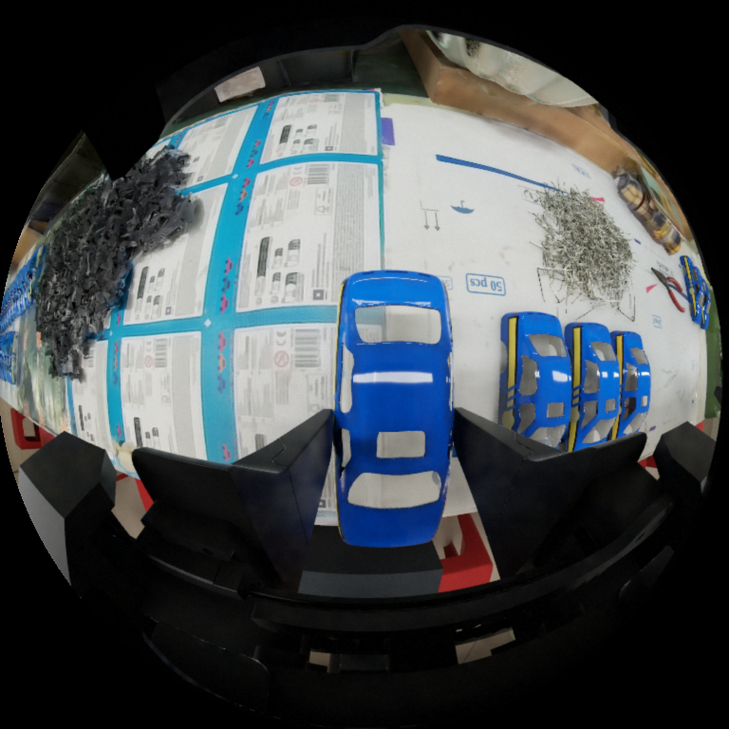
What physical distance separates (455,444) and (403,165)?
217 mm

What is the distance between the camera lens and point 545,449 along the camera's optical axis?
0.06 meters

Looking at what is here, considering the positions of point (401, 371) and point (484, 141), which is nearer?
point (401, 371)

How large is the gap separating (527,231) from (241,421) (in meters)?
0.28

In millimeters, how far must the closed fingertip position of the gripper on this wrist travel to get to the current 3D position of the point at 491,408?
101

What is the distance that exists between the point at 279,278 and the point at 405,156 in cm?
15.8

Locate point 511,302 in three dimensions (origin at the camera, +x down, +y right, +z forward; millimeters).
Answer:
(-47, 112, 167)

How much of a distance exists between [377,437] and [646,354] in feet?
1.14

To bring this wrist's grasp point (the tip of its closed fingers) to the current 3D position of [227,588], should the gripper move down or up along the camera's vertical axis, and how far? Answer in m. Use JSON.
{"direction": "down", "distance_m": 0.016}

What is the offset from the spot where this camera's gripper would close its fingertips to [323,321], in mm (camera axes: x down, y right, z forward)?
(-53, -38, 54)

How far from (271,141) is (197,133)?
5.61 inches

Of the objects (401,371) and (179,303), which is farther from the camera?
(179,303)

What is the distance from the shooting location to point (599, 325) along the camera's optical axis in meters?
0.14

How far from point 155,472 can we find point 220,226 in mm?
209

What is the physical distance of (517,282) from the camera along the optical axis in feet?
0.55

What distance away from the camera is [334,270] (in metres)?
0.16

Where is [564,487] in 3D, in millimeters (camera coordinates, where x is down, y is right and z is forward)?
(28, 45, 40)

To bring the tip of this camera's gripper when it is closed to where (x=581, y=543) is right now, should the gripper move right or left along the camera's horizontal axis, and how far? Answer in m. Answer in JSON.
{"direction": "right", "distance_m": 0.036}

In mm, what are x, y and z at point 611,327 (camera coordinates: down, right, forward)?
(-37, 248, 166)

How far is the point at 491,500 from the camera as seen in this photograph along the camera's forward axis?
6.9 cm

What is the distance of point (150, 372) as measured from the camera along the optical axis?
0.551 ft

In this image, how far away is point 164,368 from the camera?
16.8 centimetres

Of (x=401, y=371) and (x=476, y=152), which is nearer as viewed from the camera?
(x=401, y=371)

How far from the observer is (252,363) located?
0.17m

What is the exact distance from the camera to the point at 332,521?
0.16 metres
